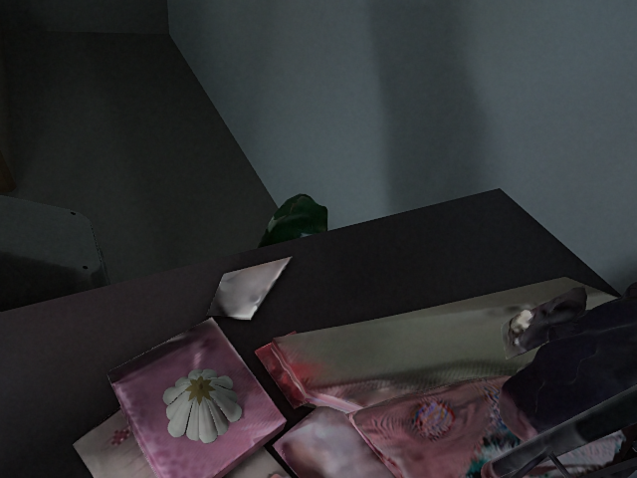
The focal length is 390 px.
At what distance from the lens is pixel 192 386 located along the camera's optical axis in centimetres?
31.1

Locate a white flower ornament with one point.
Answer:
(213, 421)

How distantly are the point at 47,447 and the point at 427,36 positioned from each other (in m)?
0.878

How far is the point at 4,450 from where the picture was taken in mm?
304

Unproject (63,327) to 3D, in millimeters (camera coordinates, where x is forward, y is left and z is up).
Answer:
(379, 250, -86)

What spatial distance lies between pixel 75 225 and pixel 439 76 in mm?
897

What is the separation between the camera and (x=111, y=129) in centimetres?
178.2

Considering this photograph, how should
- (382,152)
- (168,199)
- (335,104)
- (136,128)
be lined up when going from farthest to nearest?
(136,128) > (168,199) > (335,104) > (382,152)

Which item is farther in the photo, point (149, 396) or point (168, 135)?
point (168, 135)

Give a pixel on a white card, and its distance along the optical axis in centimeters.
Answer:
(241, 302), 43.6 centimeters

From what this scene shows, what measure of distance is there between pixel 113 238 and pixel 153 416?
1.222m

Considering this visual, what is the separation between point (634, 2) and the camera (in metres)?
0.502

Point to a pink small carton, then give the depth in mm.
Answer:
(170,460), 293 mm

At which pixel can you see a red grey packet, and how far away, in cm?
(285, 384), 36.9 cm

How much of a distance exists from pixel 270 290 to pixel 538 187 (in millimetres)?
505

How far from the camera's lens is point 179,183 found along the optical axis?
1633 mm

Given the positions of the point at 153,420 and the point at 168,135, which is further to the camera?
the point at 168,135

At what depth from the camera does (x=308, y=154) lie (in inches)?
52.53

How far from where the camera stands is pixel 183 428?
30.7cm

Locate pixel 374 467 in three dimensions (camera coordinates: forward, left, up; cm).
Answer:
(33.3, -4.8, -19.7)

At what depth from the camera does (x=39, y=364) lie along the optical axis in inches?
13.83
